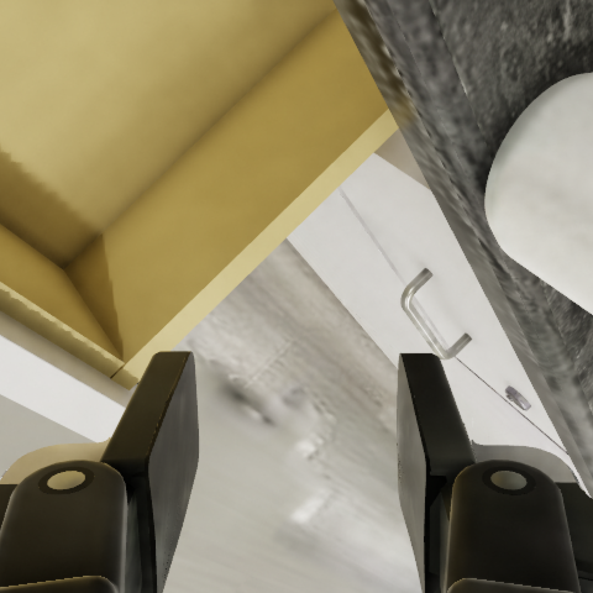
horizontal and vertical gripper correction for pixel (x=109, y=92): Left: 8.9 cm / up: 4.1 cm.
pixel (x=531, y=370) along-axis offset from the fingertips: 27.8 cm.
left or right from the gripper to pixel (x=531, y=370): Right.
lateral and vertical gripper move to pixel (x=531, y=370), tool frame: Right: 13.1 cm / down: 11.9 cm.
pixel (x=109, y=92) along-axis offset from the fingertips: 22.6 cm.
